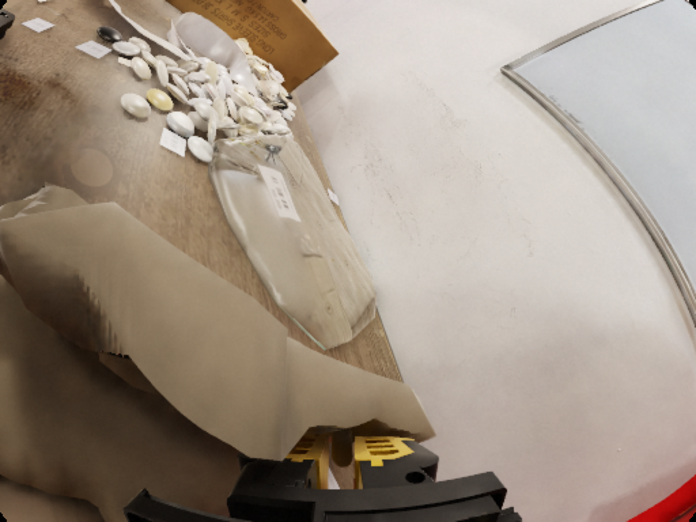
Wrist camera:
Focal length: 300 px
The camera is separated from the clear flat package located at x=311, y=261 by 37.0 centimeters.
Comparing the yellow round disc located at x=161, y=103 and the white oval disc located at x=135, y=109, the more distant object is the yellow round disc.
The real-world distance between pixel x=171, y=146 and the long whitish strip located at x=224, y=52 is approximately 36.2 centimeters.
